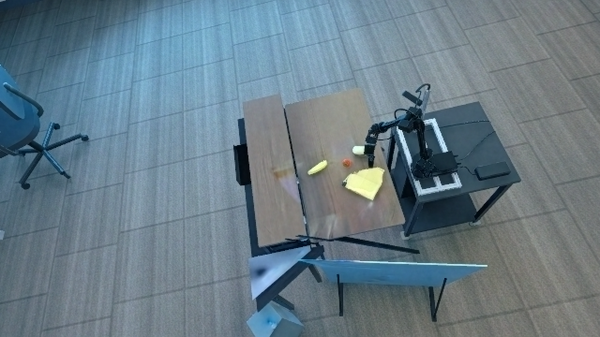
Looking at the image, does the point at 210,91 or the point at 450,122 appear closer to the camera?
the point at 450,122

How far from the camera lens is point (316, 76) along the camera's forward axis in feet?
9.687

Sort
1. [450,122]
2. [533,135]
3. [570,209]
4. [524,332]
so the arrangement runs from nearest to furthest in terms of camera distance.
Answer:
[450,122], [524,332], [570,209], [533,135]

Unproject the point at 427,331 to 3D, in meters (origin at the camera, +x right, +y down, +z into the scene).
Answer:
(0.722, 0.930, 1.957)

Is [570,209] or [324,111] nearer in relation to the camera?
[324,111]

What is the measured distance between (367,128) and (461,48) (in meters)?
1.675

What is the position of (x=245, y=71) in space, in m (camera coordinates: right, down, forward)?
(-0.495, -0.875, 3.104)

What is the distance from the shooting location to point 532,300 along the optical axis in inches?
76.78

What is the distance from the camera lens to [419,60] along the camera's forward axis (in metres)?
2.863

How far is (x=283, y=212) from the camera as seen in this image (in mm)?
1517

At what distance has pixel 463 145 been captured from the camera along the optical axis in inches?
66.20

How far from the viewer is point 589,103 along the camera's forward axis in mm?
2453

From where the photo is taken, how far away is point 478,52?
280.6 cm

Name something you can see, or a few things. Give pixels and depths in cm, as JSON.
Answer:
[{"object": "yellow cloth", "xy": [360, 183], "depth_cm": 160.8}]

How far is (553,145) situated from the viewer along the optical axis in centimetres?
235.0

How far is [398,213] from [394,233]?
75.3 cm

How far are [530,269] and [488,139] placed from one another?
0.920 meters

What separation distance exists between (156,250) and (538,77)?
3111 millimetres
